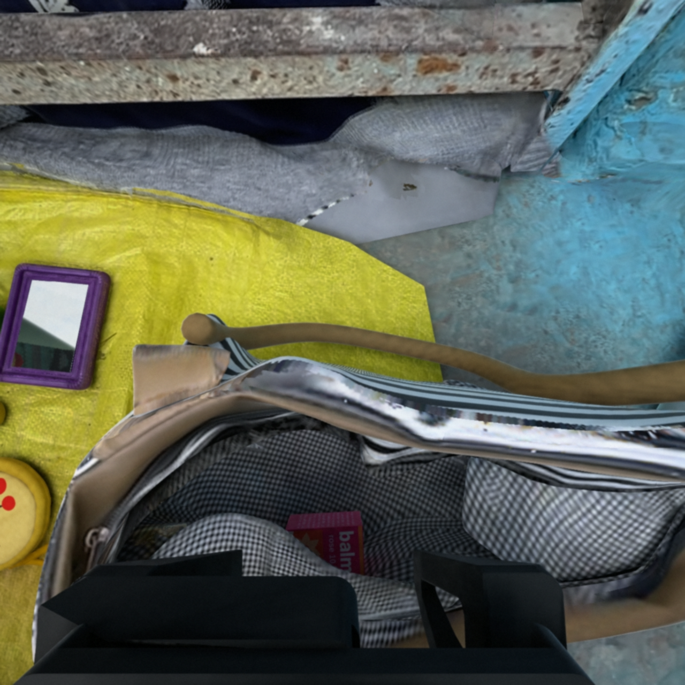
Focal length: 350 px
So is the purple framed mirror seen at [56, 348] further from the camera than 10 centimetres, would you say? Yep.
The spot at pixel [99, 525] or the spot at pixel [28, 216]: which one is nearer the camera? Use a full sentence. Of the spot at pixel [99, 525] and the spot at pixel [28, 216], nearest the camera position is the spot at pixel [99, 525].
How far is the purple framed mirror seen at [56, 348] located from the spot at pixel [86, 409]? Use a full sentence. The real-world distance between the purple framed mirror seen at [56, 348] and the spot at pixel [86, 409] is approximately 6.5 centimetres.
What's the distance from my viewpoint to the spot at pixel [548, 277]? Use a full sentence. The spot at pixel [548, 277] lies at roughly 36.4 centimetres from the camera.
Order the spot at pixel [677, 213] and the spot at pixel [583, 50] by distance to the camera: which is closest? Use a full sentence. Of the two, the spot at pixel [677, 213] and the spot at pixel [583, 50], the one nearest the camera is the spot at pixel [583, 50].
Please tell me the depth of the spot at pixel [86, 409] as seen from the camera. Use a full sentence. The estimated depth of the spot at pixel [86, 409] from the camera is 34.1 centimetres.
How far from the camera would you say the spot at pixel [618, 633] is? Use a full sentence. The spot at pixel [618, 633] is at a depth of 16.9 centimetres.
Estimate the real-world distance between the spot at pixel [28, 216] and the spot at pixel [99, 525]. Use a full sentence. The spot at pixel [28, 216] and the spot at pixel [99, 525] are 37.9 centimetres apart.
